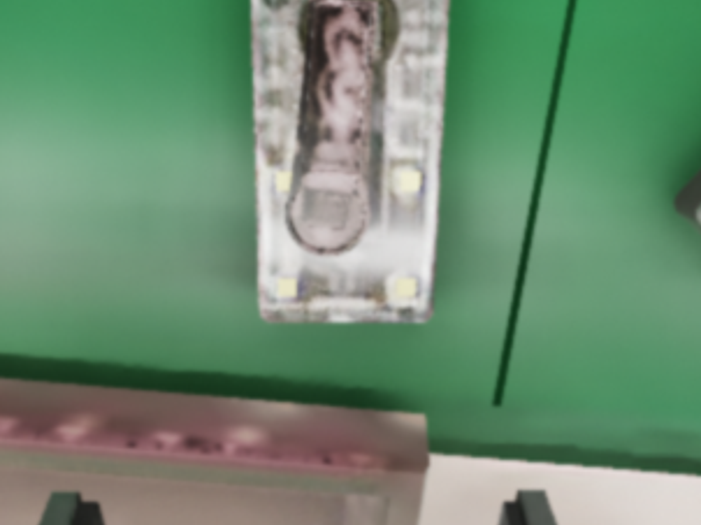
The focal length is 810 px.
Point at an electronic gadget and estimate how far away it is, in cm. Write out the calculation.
Location: (398, 152)
Edges: (255, 126), (443, 126)
Size in pixels = 443 - 255 = 188 px
Physical size ≈ 4.3 cm
Depth = focal length × physical size / size in pixels = 810 × 4.3 / 188 = 18.5 cm
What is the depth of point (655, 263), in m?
0.220
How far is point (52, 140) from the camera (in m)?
0.208
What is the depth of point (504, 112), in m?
0.206
